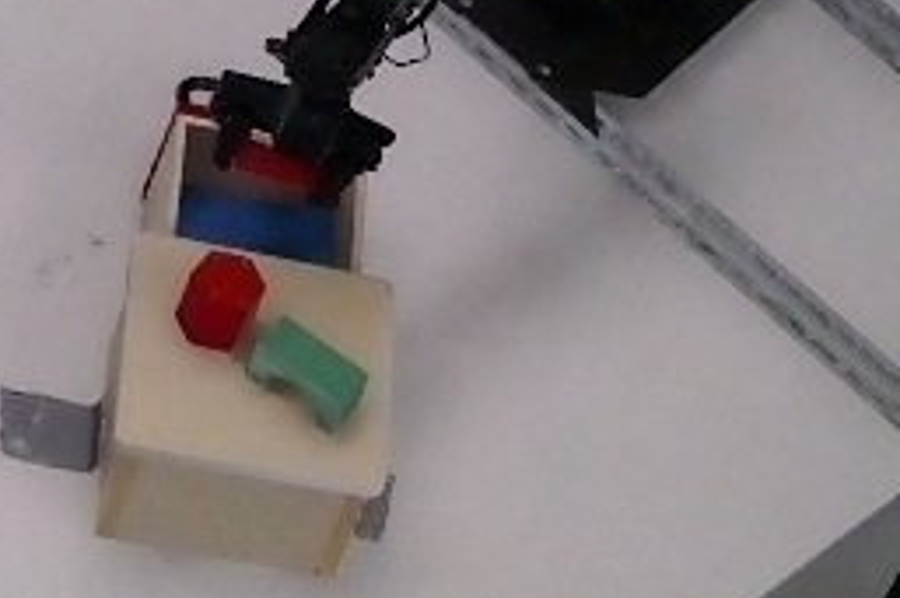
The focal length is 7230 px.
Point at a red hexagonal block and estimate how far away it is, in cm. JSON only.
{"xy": [211, 316], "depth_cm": 398.5}
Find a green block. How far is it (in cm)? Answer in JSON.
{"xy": [327, 386], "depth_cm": 397.4}
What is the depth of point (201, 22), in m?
4.288
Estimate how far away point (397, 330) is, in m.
4.181
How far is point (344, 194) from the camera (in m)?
4.157
